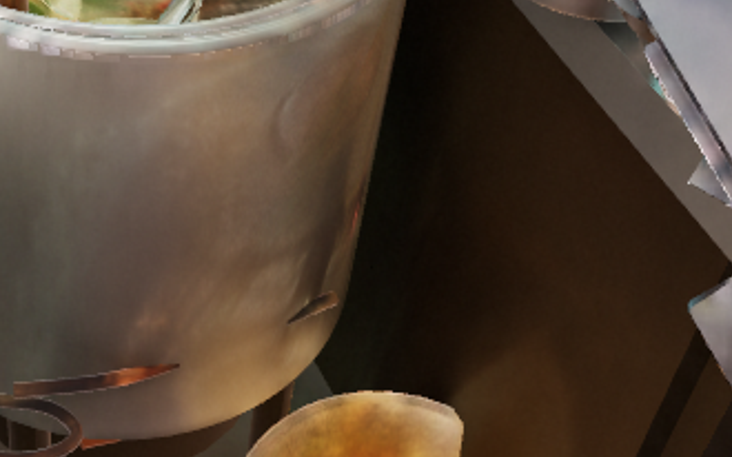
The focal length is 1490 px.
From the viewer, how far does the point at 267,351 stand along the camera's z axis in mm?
1200

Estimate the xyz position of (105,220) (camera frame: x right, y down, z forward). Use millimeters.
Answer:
(-178, -5, 1012)

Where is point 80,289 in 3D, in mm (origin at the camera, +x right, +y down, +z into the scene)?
(-205, 44, 1067)

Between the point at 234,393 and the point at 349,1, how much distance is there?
0.399m

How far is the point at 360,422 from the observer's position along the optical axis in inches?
54.44

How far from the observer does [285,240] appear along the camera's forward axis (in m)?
1.102

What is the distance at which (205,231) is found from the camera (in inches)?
41.01

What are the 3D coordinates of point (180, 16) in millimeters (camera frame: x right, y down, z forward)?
(-132, -151, 1049)

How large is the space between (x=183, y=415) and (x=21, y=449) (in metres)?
0.171

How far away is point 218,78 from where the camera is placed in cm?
93.4

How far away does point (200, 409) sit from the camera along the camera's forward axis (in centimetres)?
120.7

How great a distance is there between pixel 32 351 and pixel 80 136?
0.806ft

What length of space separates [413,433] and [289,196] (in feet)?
1.325

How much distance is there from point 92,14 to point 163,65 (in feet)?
0.557

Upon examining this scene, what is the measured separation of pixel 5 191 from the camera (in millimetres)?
1004

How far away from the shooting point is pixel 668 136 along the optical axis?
94.8 centimetres

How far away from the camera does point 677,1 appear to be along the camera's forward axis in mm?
638
